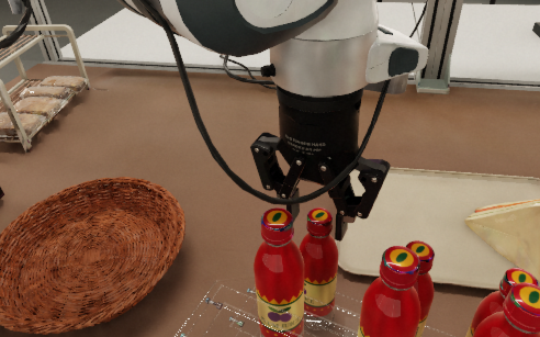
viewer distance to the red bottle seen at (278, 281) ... 38.1 centimetres
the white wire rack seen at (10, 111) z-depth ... 86.9 centimetres
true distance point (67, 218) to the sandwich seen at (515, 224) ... 71.6 centimetres
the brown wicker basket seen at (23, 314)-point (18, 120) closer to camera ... the brown wicker basket seen at (23, 314)
